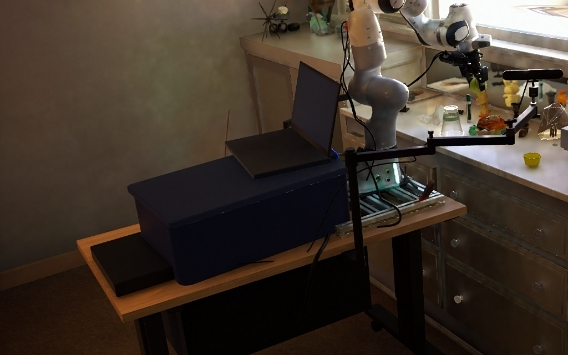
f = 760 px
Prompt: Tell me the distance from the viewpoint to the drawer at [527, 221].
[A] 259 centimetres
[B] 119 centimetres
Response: A

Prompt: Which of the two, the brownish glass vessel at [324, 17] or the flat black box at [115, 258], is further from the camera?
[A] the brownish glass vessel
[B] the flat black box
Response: A

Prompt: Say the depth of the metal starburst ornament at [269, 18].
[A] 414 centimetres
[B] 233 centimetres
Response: A

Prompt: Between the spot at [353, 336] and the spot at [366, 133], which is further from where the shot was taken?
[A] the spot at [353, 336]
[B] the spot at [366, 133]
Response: A

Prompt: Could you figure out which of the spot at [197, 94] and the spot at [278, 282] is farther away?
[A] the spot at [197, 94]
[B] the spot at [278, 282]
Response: A

